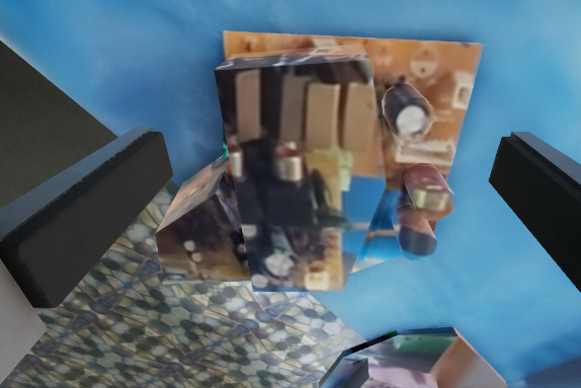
Input: Give the lateral move that would center the gripper on the brown circuit board at (352,131). Report lengths in inches.
Output: Right by 0.3 inches
Input: How far would my fingertips travel in a straight line to get to the point at (425,55) in inches?
Output: Around 2.2 inches
Input: Determine the axial distance between the fingertips and the brown circuit board at (352,131). Report lengths in inches.
Output: Around 0.8 inches
